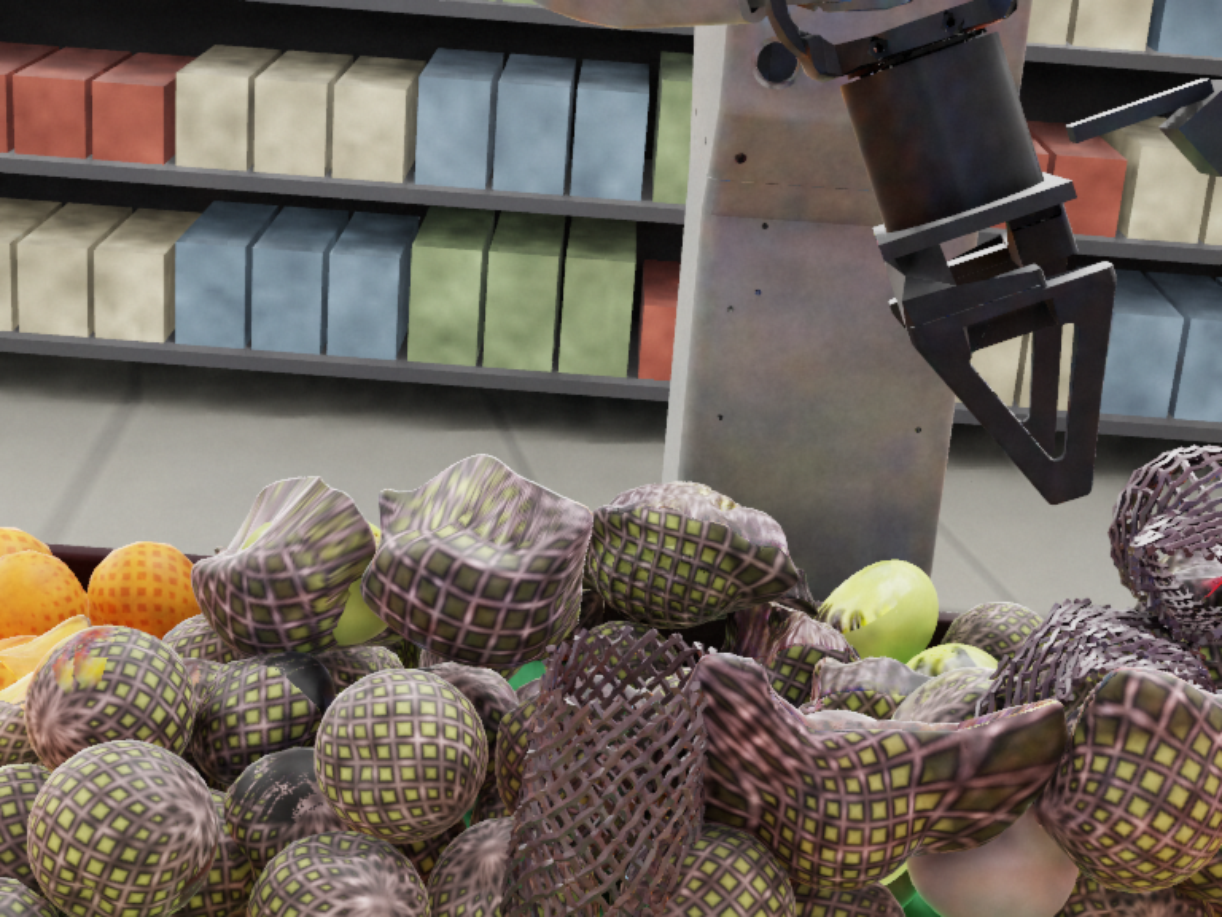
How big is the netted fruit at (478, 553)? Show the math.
Actual size ≈ 9.1 cm
Edge pixels: (456, 663), (498, 460)
Size in pixels = √((498 − 456)² + (663 − 460)²) = 207 px
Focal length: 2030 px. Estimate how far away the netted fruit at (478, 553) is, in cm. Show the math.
Distance from the camera = focal length × actual size ÷ size in pixels = 2030 × 9.1 ÷ 207 = 89.2 cm
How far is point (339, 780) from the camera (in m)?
0.828
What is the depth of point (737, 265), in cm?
134.1
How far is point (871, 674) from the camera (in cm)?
102.4
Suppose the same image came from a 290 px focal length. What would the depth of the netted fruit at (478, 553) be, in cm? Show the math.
Distance from the camera = focal length × actual size ÷ size in pixels = 290 × 9.1 ÷ 207 = 12.7 cm
